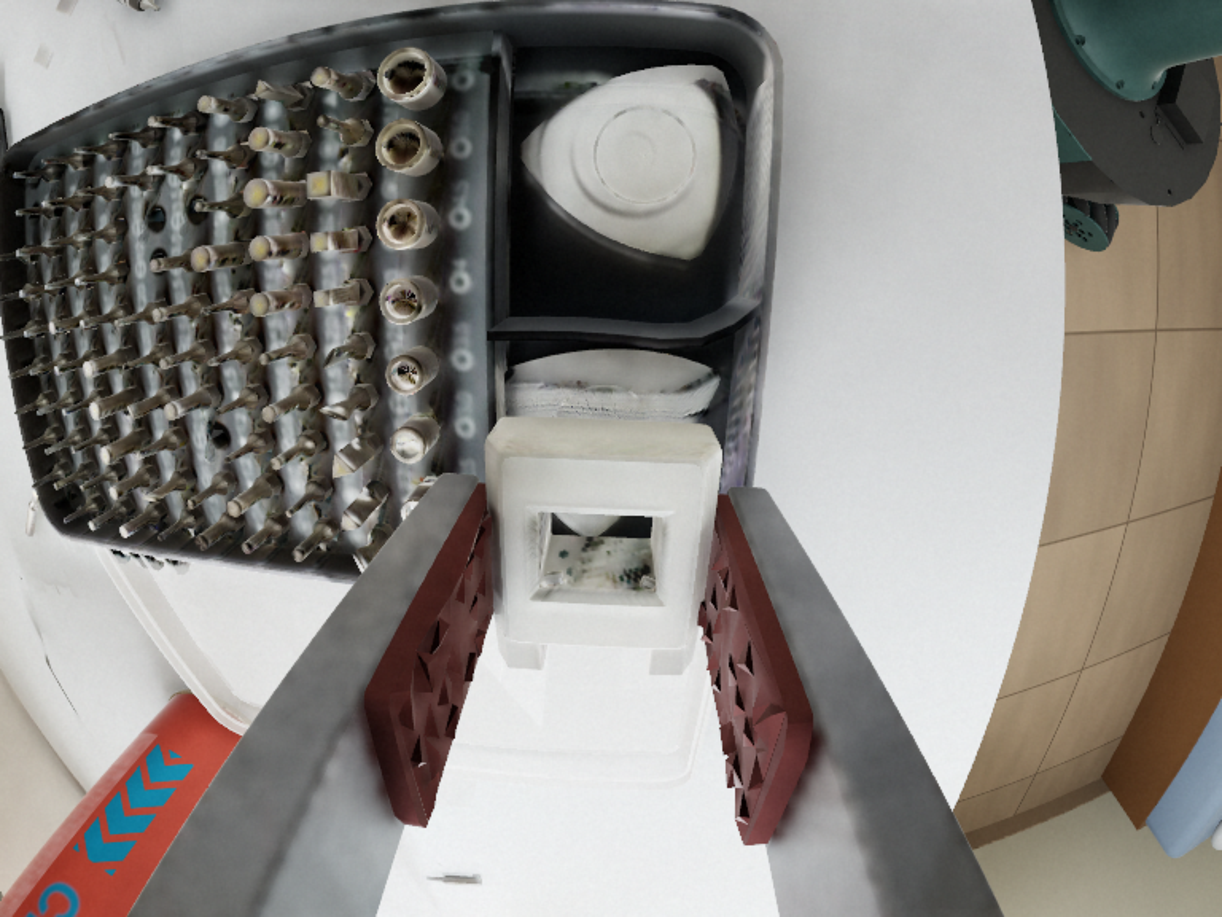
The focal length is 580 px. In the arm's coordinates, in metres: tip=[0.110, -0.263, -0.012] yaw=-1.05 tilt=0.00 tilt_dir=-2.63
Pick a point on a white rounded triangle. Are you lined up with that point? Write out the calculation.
White rounded triangle: pixel (642, 137)
Where the gripper would land: (605, 468)
Offset right in the image ≈ 0.003 m
Offset up in the image ≈ 0.056 m
Image right, in the arm's axes = (cos(yaw), sin(yaw)) = (cos(-1.05), sin(-1.05)) = (0.498, -0.867)
Image up, in the arm's axes = (-sin(yaw), cos(yaw)) = (0.867, 0.498)
Move = offset right * image right + offset up * image up = 0.003 * (0.498, -0.867) + 0.056 * (0.867, 0.498) = (0.050, 0.025) m
New position = tip + move = (0.110, -0.263) + (0.050, 0.025) = (0.160, -0.238) m
Length of the move = sqrt(0.050^2 + 0.025^2) = 0.056 m
Lined up (within 0.02 m)? 0.056 >= 0.02, so no
